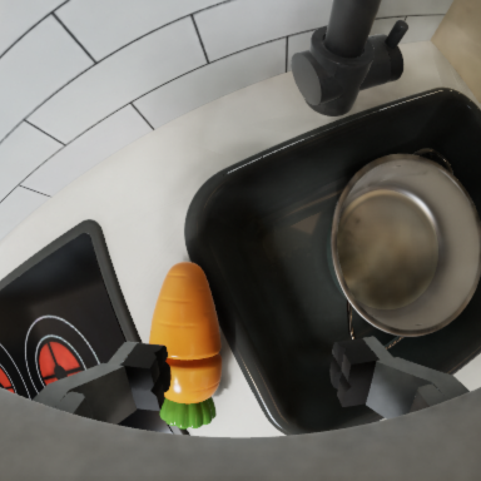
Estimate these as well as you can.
The approach depth from the fingertips to the tap lever at column 390, row 41 is about 4 cm.
Depth-wise, along the approach, the spot at column 248, row 331 lies in front of the fingers by 5 cm.
Depth aside, aligning with the tap lever at column 390, row 41 needs a move of 8 cm right and 15 cm up.
Along the tool axis, the carrot at column 192, row 313 sits beyond the tool tip by 3 cm.
